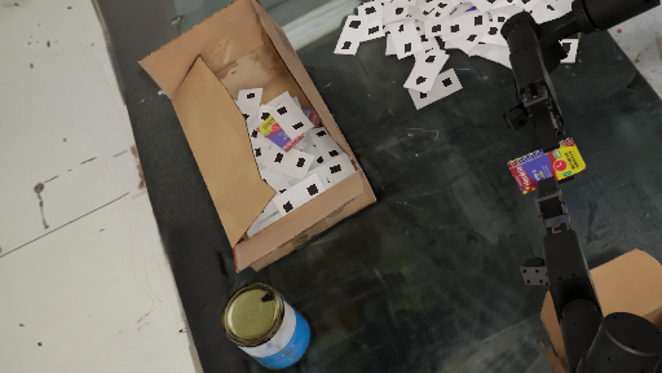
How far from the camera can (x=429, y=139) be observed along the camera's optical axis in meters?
1.651

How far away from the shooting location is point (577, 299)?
999 mm

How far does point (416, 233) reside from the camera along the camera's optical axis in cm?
157.3

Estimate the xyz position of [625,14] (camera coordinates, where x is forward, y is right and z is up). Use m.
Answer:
(1.437, 0.458, 0.267)

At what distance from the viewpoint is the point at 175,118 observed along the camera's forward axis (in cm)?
188.4

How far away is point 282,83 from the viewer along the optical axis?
5.985 ft

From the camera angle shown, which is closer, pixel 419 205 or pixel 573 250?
pixel 573 250

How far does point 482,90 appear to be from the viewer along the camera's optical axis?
1661 mm

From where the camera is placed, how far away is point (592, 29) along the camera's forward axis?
4.829 feet

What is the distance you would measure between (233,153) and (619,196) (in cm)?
64.7

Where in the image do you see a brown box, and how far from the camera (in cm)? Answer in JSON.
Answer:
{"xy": [184, 74], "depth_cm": 172.0}

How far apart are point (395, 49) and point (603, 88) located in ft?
1.316

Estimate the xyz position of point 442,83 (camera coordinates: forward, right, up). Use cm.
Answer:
(169.4, 20.5, 18.9)

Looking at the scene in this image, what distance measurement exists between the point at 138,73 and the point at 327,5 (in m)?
0.438

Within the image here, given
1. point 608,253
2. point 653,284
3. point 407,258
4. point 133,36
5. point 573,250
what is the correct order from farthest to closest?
1. point 133,36
2. point 407,258
3. point 608,253
4. point 653,284
5. point 573,250

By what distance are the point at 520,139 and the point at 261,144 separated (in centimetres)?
47.0

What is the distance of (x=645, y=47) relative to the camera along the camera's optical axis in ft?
5.210

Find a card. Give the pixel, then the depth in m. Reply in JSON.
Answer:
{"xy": [251, 96], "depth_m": 1.781}

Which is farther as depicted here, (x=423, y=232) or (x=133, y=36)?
(x=133, y=36)
